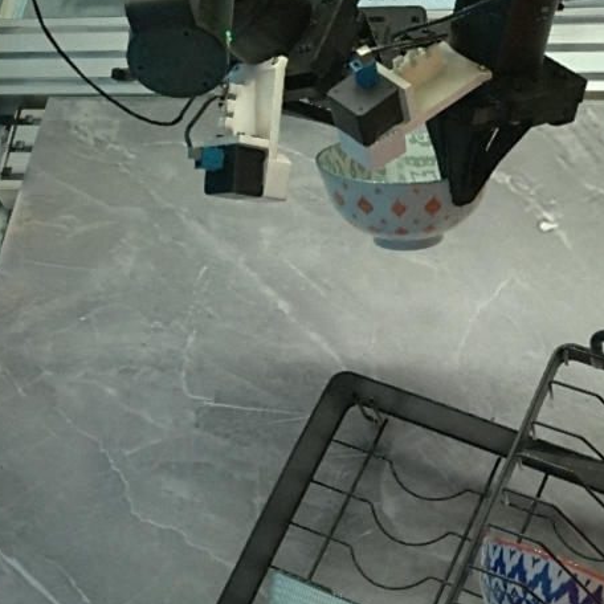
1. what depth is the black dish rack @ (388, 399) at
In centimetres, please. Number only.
104.5
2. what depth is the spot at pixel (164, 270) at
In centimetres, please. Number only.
121.3
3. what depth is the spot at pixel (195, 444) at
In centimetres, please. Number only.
112.3
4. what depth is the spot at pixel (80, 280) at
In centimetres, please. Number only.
122.9
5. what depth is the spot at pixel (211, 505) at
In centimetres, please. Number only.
109.4
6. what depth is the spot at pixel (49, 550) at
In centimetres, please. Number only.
110.5
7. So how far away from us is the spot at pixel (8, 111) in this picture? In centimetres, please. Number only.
138.2
